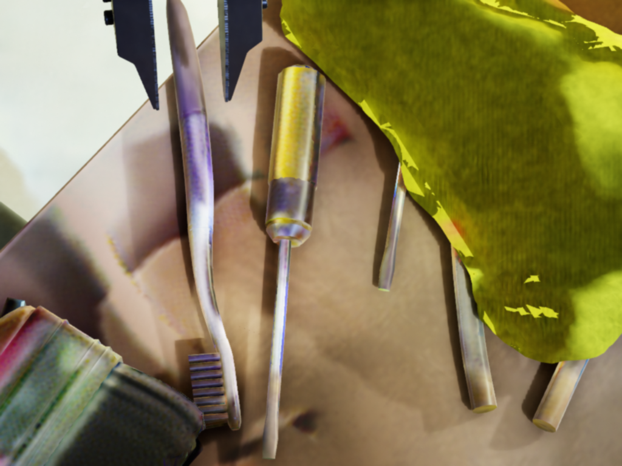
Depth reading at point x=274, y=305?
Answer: about 585 mm
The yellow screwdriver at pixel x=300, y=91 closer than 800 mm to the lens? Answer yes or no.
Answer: yes
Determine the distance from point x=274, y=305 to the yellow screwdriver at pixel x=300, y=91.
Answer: about 86 mm
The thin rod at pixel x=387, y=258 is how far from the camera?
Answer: about 597 mm
